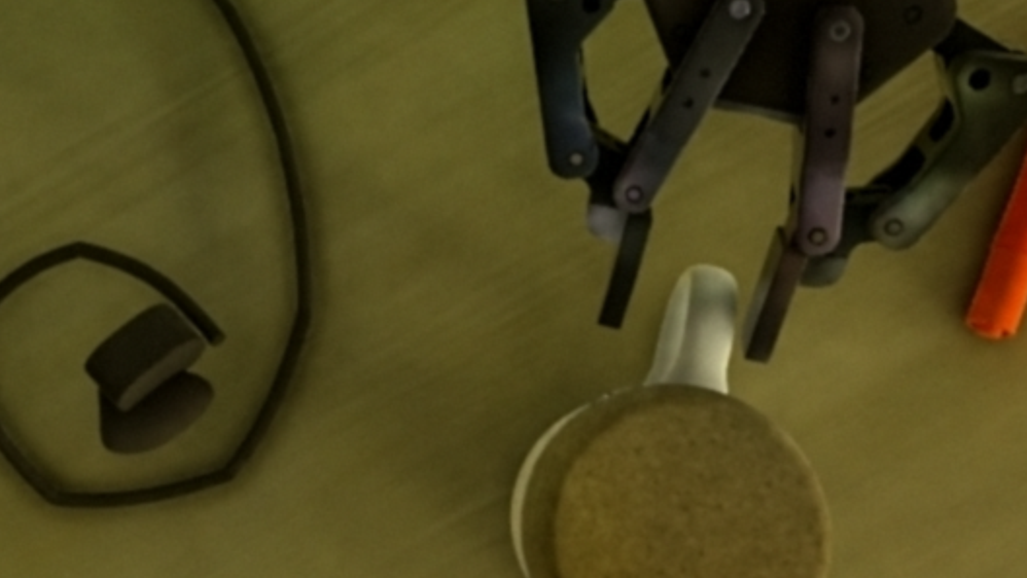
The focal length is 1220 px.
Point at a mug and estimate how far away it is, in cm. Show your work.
Location: (633, 555)
Edges: (517, 553), (791, 438)
Span in pixels = √((791 - 517)² + (553 - 438)²) = 297 px
Physical span ≈ 8.2 cm
Distance from the camera = focal length · physical span / span in pixels = 1220 · 8.2 / 297 = 33.7 cm
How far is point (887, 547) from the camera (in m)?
0.43
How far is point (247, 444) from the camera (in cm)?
45.1
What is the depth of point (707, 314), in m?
0.37
